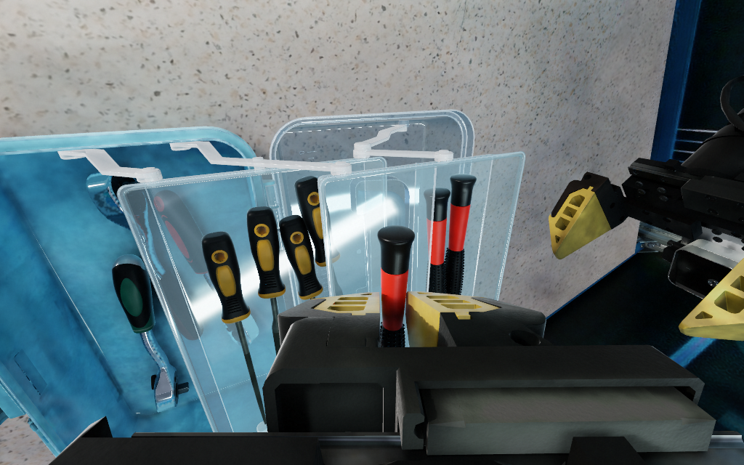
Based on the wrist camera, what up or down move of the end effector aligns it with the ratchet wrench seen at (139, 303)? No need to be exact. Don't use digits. down four centimetres
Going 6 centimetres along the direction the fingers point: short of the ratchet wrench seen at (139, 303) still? yes
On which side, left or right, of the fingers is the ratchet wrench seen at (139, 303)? left
